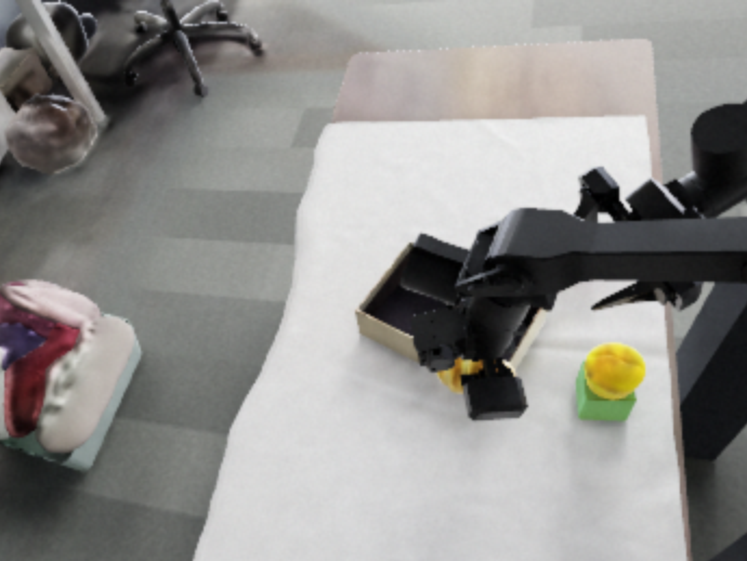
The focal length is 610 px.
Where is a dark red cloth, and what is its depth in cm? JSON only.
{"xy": [18, 393], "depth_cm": 177.4}
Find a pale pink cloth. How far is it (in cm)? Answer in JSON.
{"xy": [59, 310], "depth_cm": 191.5}
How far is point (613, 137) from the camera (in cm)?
111.1
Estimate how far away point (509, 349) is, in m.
0.685
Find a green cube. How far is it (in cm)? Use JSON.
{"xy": [616, 410], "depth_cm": 80.5}
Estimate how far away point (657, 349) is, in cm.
87.3
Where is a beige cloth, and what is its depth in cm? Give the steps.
Location: (70, 406)
Edge pixels: (48, 452), (108, 316)
Apparent size = sqrt((108 - 48)^2 + (452 - 316)^2) = 149 px
True size: about 43.6 cm
Distance = focal length * true size / apparent size = 610 * 43.6 / 149 = 178.5 cm
